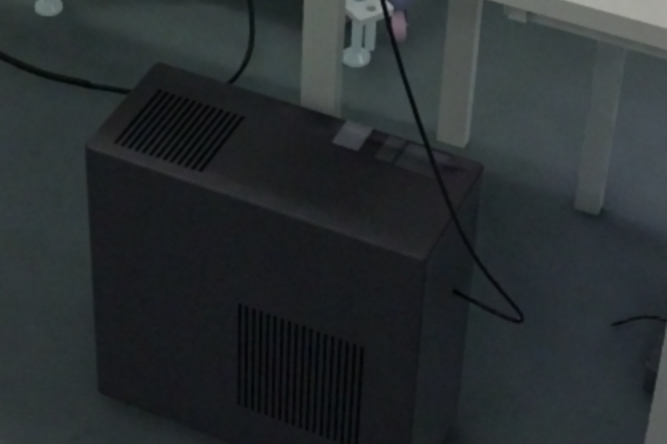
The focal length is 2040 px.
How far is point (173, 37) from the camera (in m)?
3.176
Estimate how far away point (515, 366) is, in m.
2.615
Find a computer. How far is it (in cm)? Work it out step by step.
Position in the image: (301, 328)
Edge pixels: (88, 222), (465, 344)
Span in pixels = sqrt((465 - 88)**2 + (344 - 222)**2) = 396 px
Real span ~ 46.5 cm
Depth = focal length * real span / span in pixels = 2040 * 46.5 / 396 = 239.5 cm
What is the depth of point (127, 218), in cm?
235.2
